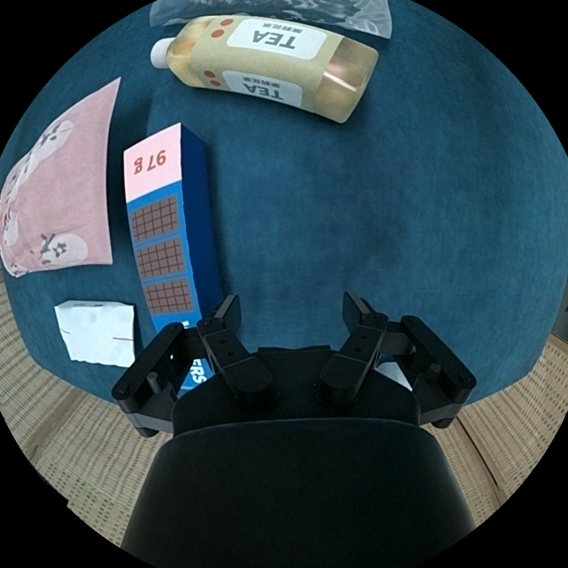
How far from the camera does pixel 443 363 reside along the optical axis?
64 millimetres

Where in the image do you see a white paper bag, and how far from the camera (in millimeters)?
(104, 334), 194 millimeters

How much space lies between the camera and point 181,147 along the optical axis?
111 mm

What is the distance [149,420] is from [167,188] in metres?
0.131

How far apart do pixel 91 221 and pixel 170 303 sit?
0.320 ft

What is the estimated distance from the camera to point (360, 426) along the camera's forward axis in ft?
0.083

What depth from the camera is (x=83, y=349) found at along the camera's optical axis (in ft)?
0.636

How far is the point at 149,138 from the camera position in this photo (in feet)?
0.350

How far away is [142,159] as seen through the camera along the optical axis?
0.365ft

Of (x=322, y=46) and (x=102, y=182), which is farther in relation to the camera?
(x=102, y=182)

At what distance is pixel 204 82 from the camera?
0.110 m

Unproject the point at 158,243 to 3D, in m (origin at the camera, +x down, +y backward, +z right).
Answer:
(-0.028, -0.129, -0.087)

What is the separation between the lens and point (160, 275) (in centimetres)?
13.6

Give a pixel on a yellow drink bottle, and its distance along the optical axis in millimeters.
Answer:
(317, 85), 93 millimeters

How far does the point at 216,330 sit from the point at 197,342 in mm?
15

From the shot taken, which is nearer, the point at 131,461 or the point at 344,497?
the point at 344,497

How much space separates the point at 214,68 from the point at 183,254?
0.455ft

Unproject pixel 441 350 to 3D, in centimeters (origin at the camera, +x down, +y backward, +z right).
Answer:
(2.9, -7.2, 6.8)

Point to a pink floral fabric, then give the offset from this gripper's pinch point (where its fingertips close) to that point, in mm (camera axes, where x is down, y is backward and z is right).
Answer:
(65, 209), offset (-75, 52, -184)

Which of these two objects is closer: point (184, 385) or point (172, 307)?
point (172, 307)
